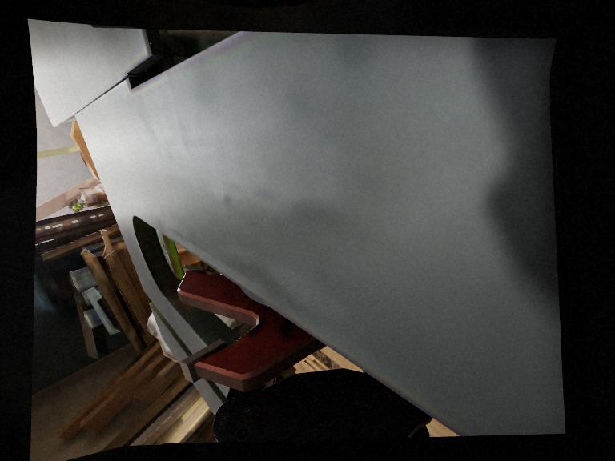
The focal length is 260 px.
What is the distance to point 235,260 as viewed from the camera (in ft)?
0.35

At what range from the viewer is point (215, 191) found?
0.10 meters

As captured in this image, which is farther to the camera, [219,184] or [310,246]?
[219,184]

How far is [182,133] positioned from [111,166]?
0.584ft

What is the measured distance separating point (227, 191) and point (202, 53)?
4.1 centimetres

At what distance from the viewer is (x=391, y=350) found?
61 mm

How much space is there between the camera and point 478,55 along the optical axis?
0.108 feet

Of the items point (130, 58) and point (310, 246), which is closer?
point (310, 246)

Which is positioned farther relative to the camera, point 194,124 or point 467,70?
point 194,124

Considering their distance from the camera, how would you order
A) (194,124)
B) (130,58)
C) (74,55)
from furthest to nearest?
1. (74,55)
2. (130,58)
3. (194,124)

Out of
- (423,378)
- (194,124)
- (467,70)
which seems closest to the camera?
(467,70)

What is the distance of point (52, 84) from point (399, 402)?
1.615ft

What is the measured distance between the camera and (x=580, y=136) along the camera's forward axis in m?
0.01

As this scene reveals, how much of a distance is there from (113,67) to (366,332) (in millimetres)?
177

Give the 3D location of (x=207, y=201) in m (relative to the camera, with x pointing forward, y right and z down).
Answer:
(0.108, -0.042, -0.012)

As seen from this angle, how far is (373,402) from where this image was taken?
10.5 cm

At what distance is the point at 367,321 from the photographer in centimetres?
6.4

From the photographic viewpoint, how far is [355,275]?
0.201 feet

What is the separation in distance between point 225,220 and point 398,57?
0.08m

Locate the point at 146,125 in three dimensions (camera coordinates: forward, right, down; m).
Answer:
(0.129, -0.080, -0.053)

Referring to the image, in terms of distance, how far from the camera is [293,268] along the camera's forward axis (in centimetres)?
7.9

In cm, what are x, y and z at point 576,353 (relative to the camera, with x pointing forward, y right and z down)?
(1.8, 1.8, 0.8)
